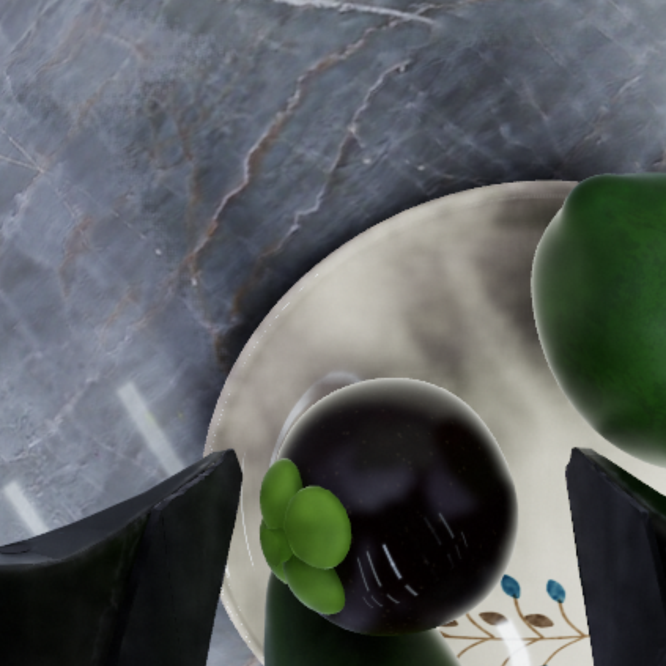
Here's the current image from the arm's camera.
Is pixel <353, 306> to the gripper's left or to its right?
Left.

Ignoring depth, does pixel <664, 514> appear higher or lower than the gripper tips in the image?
Lower.

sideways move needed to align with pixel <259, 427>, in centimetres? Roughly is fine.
Left by 4 cm.

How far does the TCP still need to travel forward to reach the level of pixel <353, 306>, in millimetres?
39 mm.

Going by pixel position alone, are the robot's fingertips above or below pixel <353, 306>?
Below.

